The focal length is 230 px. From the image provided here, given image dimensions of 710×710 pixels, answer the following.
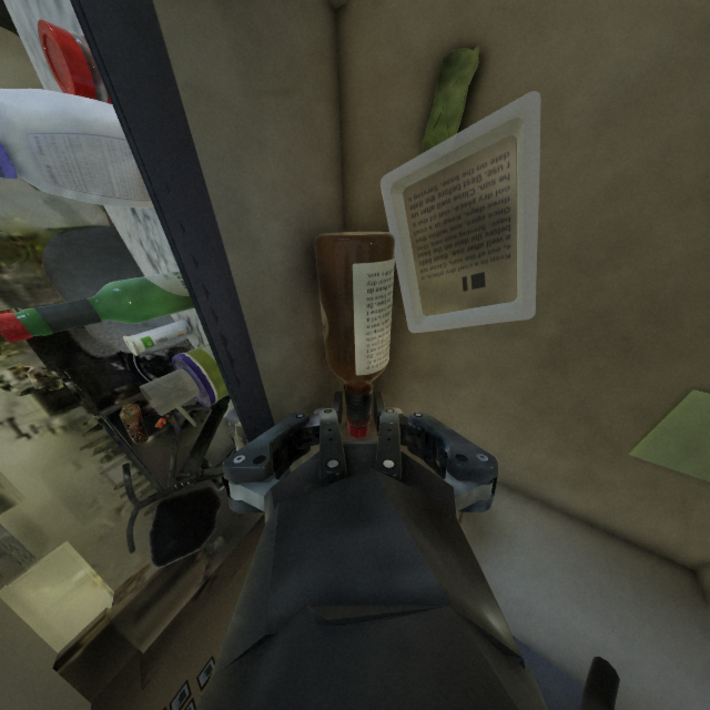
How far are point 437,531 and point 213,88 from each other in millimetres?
171

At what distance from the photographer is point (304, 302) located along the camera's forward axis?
16.0 cm

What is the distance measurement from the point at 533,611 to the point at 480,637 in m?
0.16

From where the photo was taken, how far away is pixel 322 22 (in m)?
0.12

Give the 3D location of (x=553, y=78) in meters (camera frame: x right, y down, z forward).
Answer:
(0.082, -0.115, 0.094)

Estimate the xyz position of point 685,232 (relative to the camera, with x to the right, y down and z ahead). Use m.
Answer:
(0.136, -0.050, 0.093)

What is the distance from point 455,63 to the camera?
10.1 cm

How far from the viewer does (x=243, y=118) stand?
0.10 metres

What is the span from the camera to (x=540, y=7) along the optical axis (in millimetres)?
88

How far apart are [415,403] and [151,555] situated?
1695 mm

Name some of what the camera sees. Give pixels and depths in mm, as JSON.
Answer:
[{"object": "white cylindrical container", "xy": [175, 331], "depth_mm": 400}, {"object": "plastic tray", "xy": [450, 203], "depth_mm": 129}, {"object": "brown sauce bottle", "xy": [363, 324], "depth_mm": 146}, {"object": "green bottle", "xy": [121, 303], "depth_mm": 239}, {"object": "green strip", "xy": [456, 61], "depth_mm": 100}]

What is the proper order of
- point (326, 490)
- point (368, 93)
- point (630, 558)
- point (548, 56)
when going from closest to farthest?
point (326, 490), point (548, 56), point (368, 93), point (630, 558)

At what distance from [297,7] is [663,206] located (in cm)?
18.3

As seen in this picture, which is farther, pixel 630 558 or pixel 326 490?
pixel 630 558

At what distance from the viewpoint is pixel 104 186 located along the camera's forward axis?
0.641 feet

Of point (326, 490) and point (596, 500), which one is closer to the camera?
point (326, 490)

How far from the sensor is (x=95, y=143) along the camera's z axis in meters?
0.18

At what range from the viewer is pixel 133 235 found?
1.236 ft
